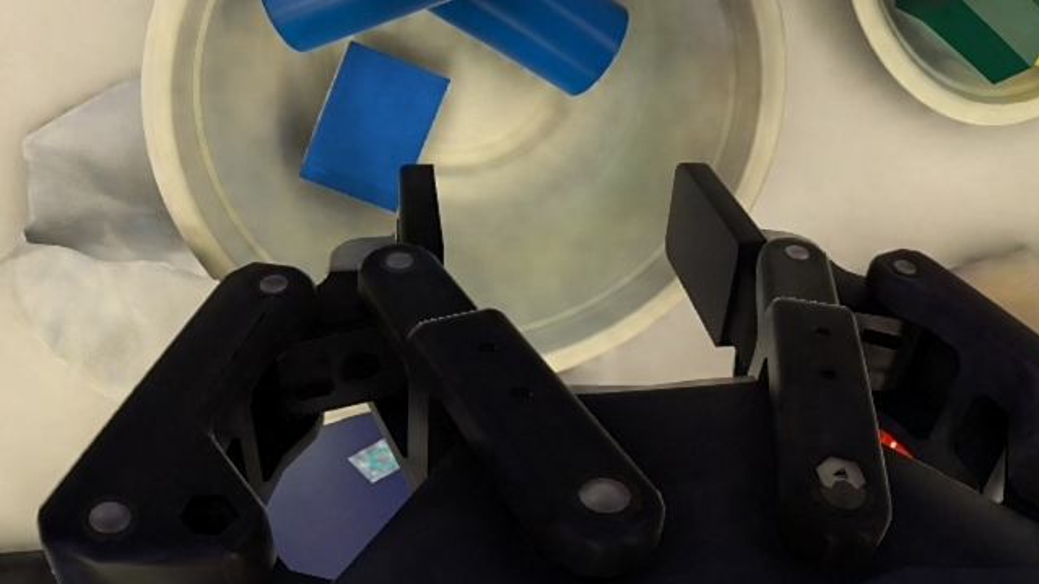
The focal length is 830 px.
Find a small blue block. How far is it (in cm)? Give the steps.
Pixel: (371, 117)
Endpoints: (346, 193), (399, 59)
Size in pixels = √((399 − 346)² + (193 − 59)²) = 144 px
Real size ≈ 4.0 cm
Depth = focal length × real size / size in pixels = 830 × 4.0 / 144 = 23.1 cm
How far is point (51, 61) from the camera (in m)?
0.24
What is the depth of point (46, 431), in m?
0.30
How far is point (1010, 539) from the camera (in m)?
0.07
